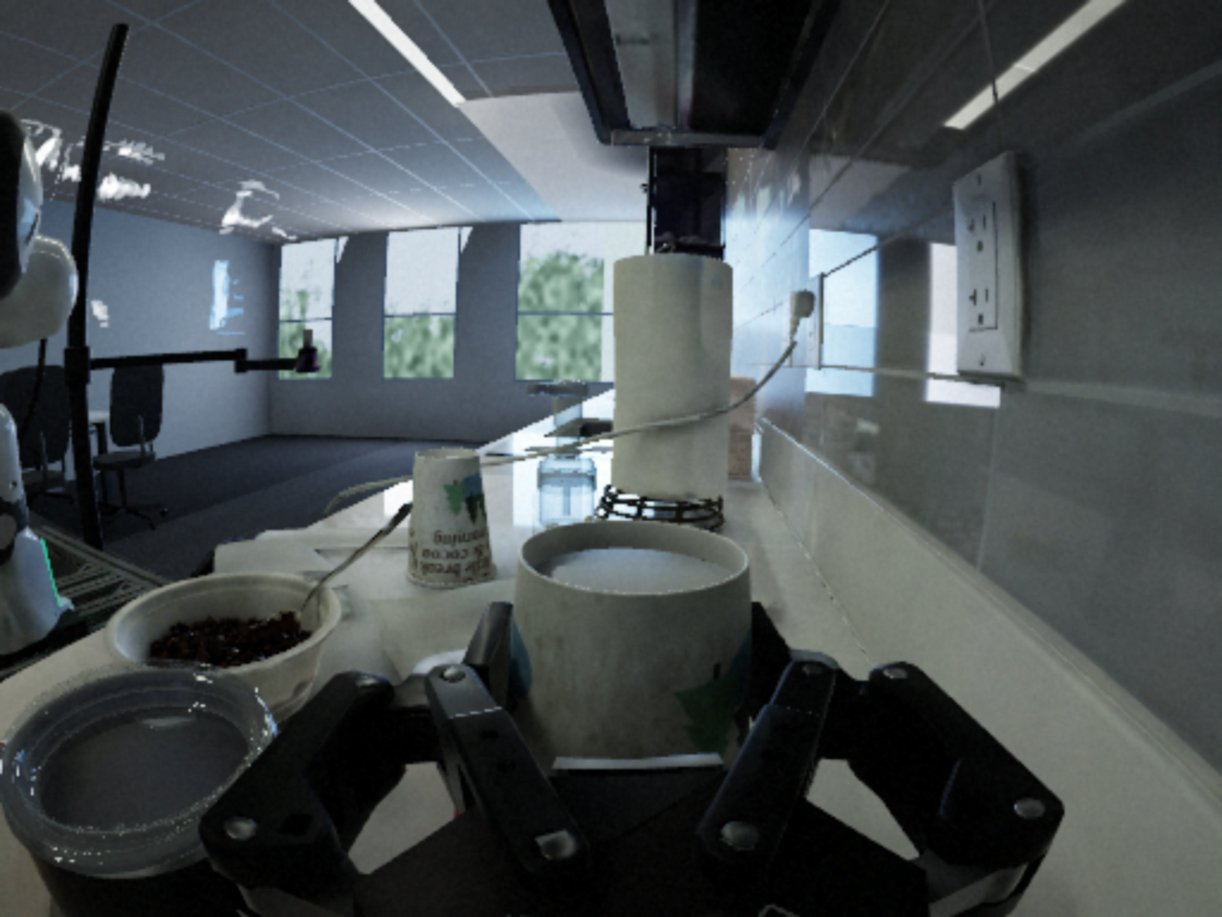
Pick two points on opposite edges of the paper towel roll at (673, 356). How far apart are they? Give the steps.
Physical span ≈ 19.3 cm
Opposite edges: (673, 253), (673, 419)
Apparent span = 419 − 253 = 166 px
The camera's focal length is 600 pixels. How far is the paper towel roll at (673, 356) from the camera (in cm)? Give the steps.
Distance from the camera = focal length × physical span / apparent span = 600 × 19.3 / 166 = 69.8 cm
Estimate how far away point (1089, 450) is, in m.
0.186
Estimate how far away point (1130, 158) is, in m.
0.141
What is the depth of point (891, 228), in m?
0.420
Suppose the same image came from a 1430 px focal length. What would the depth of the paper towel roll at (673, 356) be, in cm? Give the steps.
Distance from the camera = focal length × physical span / apparent span = 1430 × 19.3 / 166 = 166.3 cm
